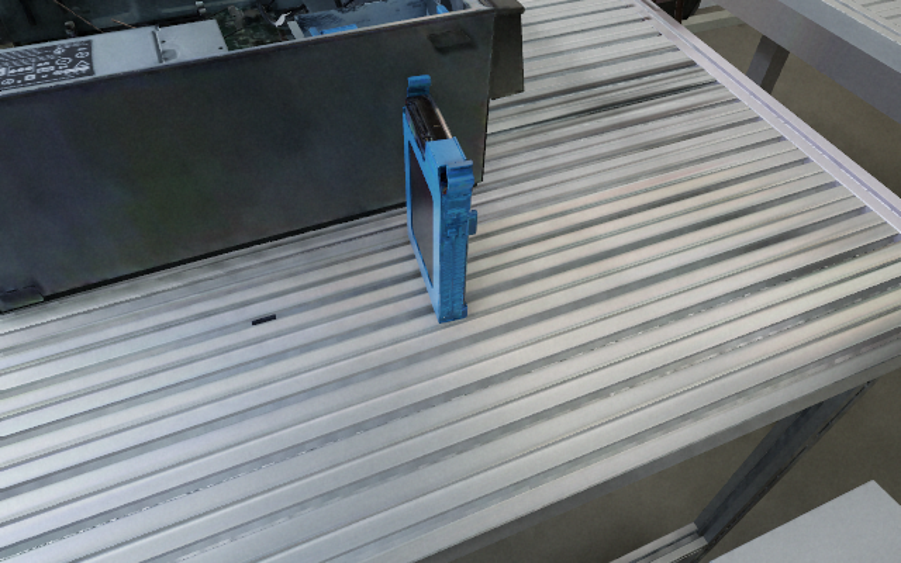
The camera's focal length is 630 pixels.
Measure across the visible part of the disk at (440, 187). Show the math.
Actual size: about 16.5 cm
Endpoints: (437, 105), (445, 321)
Size in the image = sqrt((445 - 437)^2 + (321 - 105)^2) = 216 px
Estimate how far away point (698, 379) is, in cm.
47.3
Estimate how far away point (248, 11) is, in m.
0.76
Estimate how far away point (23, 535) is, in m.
0.39
